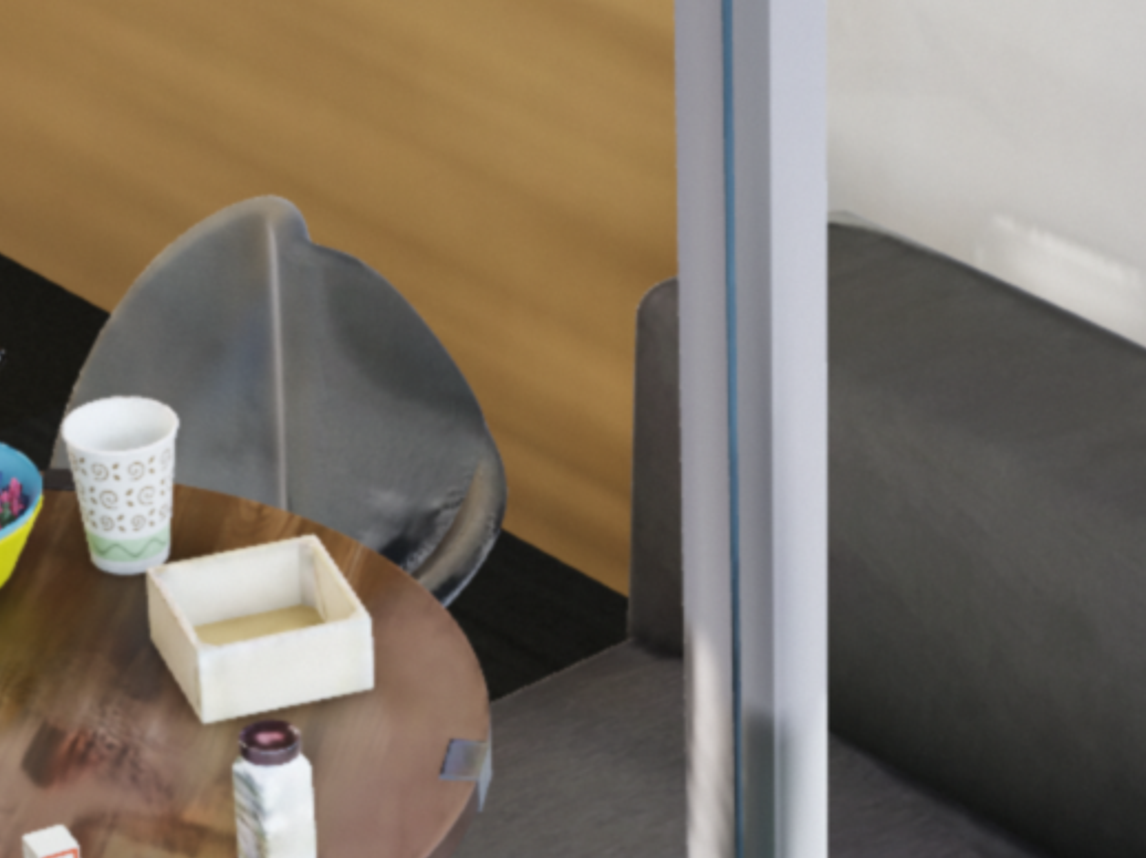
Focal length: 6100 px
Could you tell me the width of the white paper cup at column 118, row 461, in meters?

0.07 meters

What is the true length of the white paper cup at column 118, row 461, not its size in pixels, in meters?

0.13 meters

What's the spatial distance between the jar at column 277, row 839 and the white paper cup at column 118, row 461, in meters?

0.44 meters

